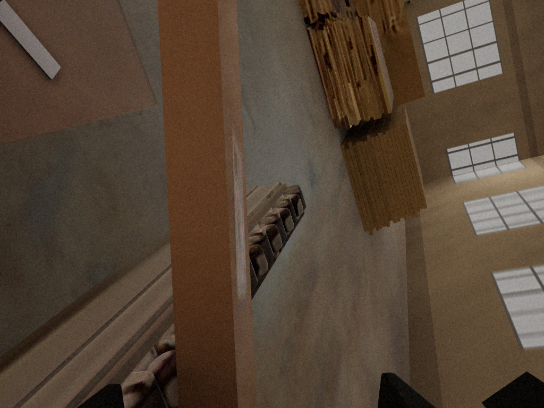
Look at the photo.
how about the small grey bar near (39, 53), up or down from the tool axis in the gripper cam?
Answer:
up
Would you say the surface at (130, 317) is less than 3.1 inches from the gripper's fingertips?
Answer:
no
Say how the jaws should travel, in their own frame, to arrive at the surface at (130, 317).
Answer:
left: 3.1 inches; down: 3.0 inches; forward: 5.6 inches
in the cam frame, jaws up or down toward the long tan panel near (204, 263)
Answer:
up
